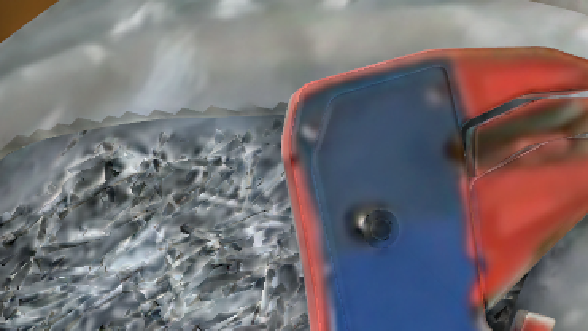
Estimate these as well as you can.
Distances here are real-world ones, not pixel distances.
Input: Say how far the spot at pixel (525, 299) is from the spot at pixel (239, 155).
Output: ~8.5 cm
Input: The spot at pixel (45, 245) from the spot at pixel (193, 13), distance?
Output: ~6.9 cm
Input: What's the camera depth reading for the spot at pixel (137, 155)?
Output: ~30.5 cm
Input: distance between the spot at pixel (150, 236) and the spot at pixel (283, 314)?
Output: ~4.1 cm
Input: How far does the camera sit from the spot at pixel (525, 299)?
Output: ~26.4 cm
